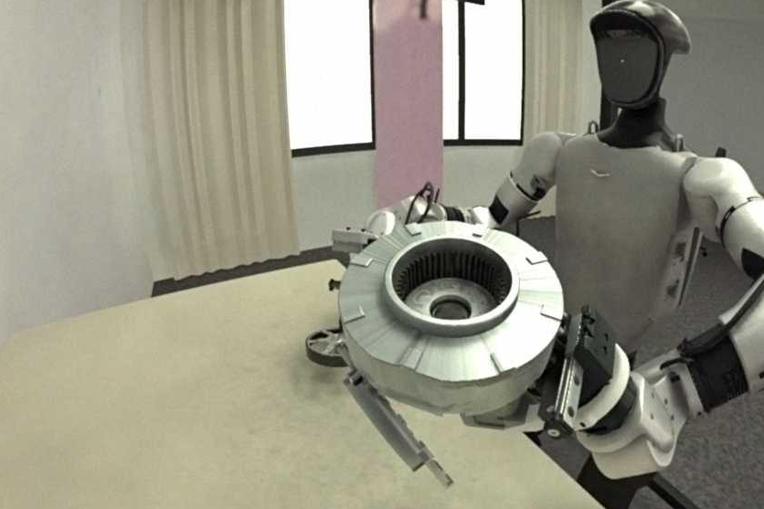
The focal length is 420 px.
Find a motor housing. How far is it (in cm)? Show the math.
Location: (473, 266)
Opposite edges: (366, 415), (512, 235)
Apparent span = √((512 − 366)² + (415 − 235)²) = 232 px
Real span ≈ 10.8 cm
Distance from the camera = focal length × real span / apparent span = 420 × 10.8 / 232 = 19.6 cm
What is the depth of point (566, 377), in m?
0.20
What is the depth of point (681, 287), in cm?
46.9
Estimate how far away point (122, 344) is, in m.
0.63
